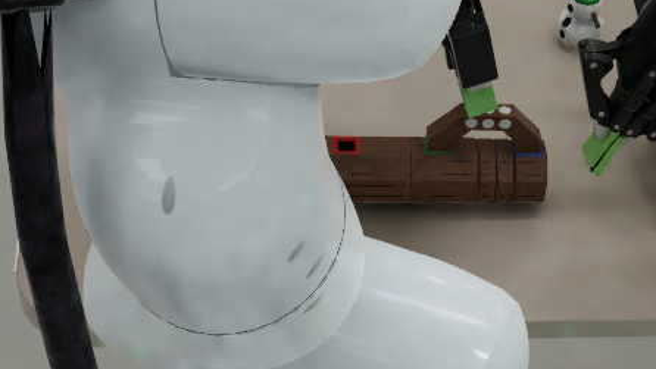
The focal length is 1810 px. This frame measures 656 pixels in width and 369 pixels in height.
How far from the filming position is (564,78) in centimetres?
154.5

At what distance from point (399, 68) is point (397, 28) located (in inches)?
1.04

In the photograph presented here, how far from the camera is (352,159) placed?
54.15 inches

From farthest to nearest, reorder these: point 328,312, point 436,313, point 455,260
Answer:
point 455,260, point 436,313, point 328,312

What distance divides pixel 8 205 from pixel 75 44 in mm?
2076

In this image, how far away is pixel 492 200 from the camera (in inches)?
54.94

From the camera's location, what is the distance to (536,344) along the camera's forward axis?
2597 mm

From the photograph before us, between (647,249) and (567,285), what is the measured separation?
8.1 cm

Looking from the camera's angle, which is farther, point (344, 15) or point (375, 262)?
point (375, 262)

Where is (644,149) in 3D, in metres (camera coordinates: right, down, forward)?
(0.261, -0.029, 1.478)

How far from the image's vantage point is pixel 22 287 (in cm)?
132.2

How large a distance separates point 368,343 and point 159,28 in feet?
0.966

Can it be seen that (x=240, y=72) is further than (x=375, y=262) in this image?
No

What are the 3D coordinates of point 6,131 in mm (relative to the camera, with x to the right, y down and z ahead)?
(-123, -20, 701)

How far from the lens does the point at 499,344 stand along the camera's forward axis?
3.144 feet

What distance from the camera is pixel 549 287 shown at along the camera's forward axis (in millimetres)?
1348

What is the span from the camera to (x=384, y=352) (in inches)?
37.56
